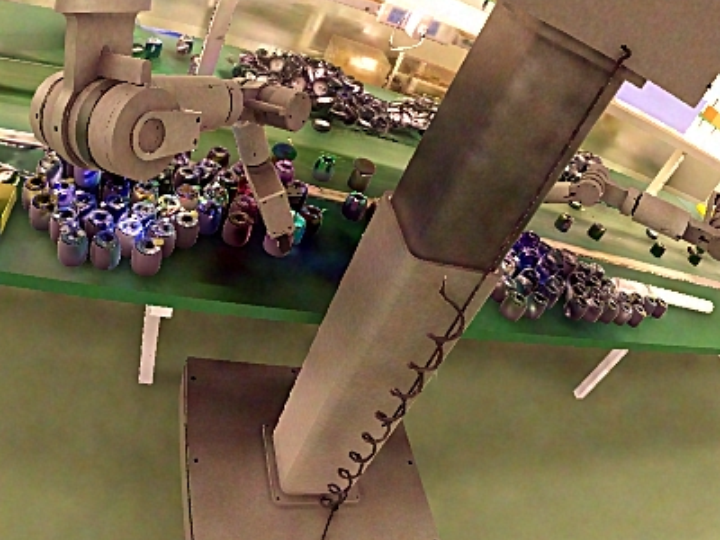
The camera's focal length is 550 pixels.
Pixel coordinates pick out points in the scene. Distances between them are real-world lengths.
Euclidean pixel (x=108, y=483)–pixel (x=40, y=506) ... 8.0 inches
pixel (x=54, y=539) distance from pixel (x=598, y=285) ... 61.1 inches
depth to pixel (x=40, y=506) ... 45.3 inches
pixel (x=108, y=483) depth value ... 50.4 inches
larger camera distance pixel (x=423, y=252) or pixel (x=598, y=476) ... pixel (x=598, y=476)
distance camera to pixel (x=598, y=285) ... 52.7 inches
